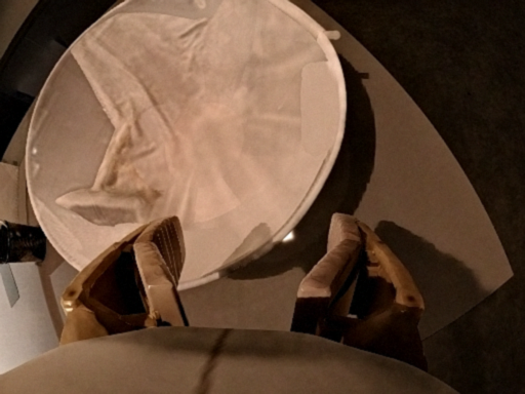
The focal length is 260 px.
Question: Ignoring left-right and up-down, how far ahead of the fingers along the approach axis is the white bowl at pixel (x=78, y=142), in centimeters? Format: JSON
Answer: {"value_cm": 12.1}

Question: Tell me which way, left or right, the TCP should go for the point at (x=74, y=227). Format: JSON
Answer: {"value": "left"}

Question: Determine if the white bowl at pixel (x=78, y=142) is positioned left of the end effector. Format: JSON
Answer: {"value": true}

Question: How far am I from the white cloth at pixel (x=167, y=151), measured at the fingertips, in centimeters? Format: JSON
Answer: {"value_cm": 19.1}

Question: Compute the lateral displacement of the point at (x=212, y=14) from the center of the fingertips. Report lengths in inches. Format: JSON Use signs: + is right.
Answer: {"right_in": -2.0}

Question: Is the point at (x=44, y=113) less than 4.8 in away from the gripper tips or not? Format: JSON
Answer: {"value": false}

